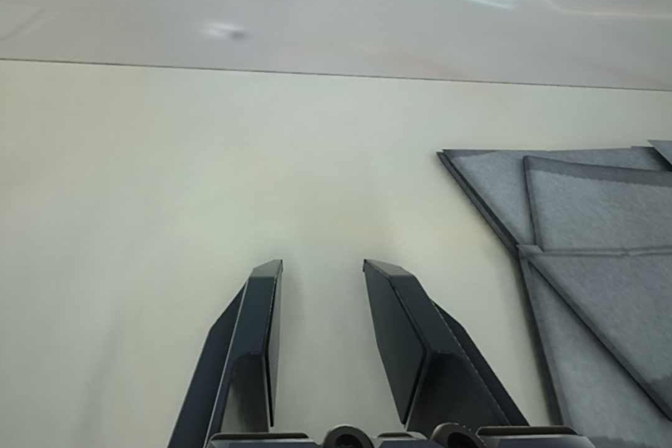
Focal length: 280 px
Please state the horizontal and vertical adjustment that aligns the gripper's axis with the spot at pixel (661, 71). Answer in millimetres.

343 right and 67 up

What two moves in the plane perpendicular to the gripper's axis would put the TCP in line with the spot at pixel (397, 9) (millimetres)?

99 right and 128 up

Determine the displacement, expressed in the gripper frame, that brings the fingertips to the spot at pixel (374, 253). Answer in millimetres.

28 right, 20 down and 33 forward

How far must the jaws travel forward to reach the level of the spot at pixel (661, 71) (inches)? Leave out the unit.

8.8

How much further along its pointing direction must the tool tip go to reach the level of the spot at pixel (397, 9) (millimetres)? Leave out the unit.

303

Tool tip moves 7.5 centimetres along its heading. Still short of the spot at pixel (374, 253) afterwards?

No

